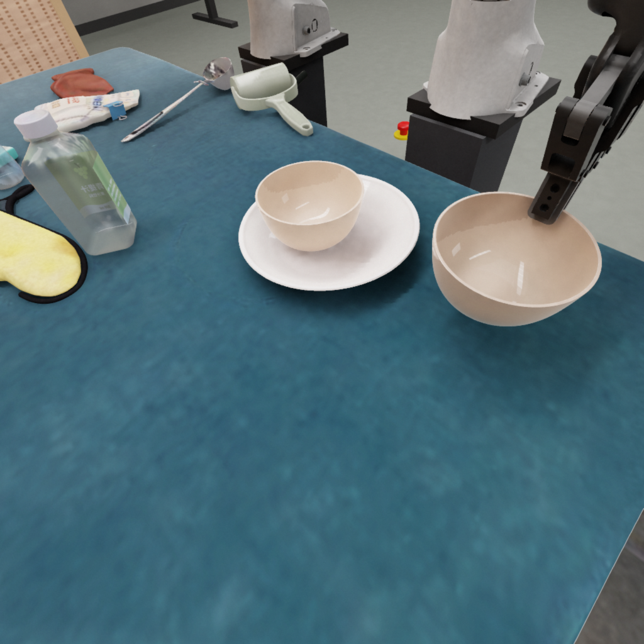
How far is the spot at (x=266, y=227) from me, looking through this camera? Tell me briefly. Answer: 0.436m, roughly.
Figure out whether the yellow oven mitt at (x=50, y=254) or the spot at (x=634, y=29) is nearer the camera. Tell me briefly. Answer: Looks like the spot at (x=634, y=29).
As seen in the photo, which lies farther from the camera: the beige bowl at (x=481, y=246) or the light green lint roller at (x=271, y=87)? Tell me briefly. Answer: The light green lint roller, it's more distant.
